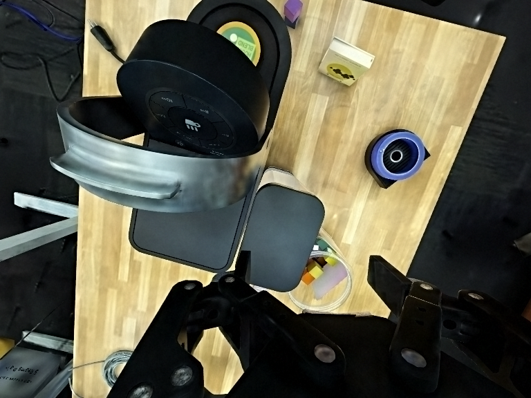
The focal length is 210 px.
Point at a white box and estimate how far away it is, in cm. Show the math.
Pixel: (343, 60)
Edge pixels: (325, 53), (364, 72)
Span in pixels = √((364 − 325)² + (72 − 53)²) = 43 px
True span ≈ 8.2 cm
Distance from the camera = focal length × true span ÷ span in pixels = 210 × 8.2 ÷ 43 = 40.0 cm
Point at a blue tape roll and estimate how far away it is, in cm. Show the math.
Pixel: (377, 154)
Edge pixels: (398, 132), (398, 180)
Span in pixels = 180 − 132 = 48 px
True span ≈ 10.3 cm
Distance from the camera = focal length × true span ÷ span in pixels = 210 × 10.3 ÷ 48 = 45.1 cm
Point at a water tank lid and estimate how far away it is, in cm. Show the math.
Pixel: (278, 236)
Edge pixels: (245, 228), (313, 248)
Span in pixels = √((313 − 245)² + (248 − 228)²) = 71 px
True span ≈ 7.7 cm
Distance from the camera = focal length × true span ÷ span in pixels = 210 × 7.7 ÷ 71 = 22.8 cm
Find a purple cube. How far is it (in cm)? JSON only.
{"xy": [295, 7], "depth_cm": 39.6}
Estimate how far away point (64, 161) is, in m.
0.094
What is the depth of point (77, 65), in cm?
115.3
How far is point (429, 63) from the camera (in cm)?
45.5
